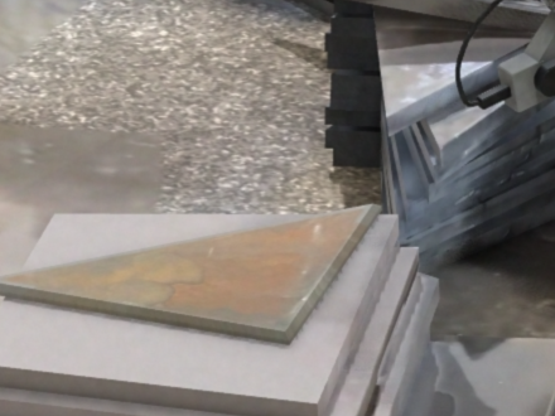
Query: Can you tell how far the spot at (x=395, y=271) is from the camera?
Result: 279 cm
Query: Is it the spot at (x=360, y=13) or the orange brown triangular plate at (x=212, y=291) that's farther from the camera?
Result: the spot at (x=360, y=13)
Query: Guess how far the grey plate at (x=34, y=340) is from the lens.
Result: 268 cm
